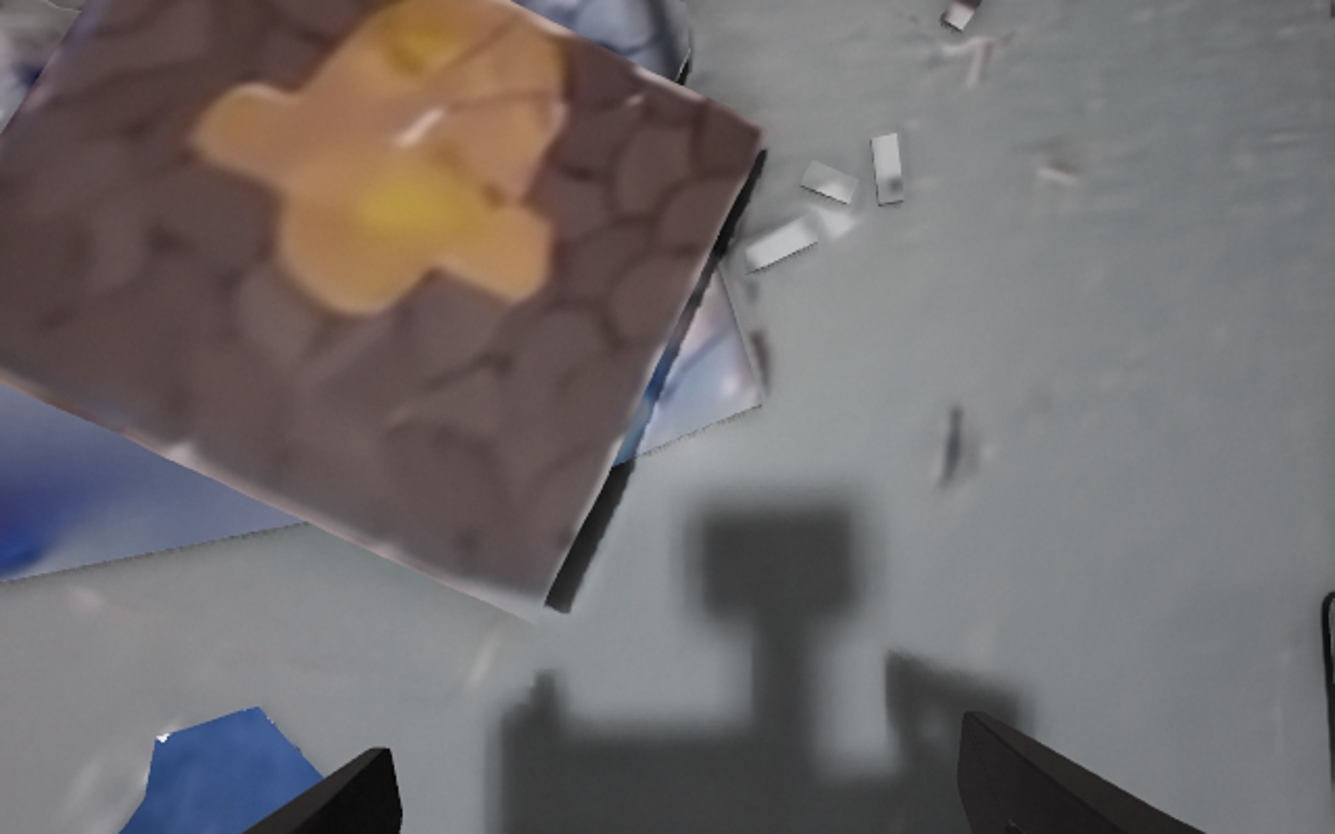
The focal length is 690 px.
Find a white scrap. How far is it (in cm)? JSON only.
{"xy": [791, 236], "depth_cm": 18.8}
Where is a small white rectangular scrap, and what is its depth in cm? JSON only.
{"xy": [887, 163], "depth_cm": 18.8}
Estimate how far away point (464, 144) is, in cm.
17.2
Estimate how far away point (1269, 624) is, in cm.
17.7
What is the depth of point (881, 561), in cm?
18.3
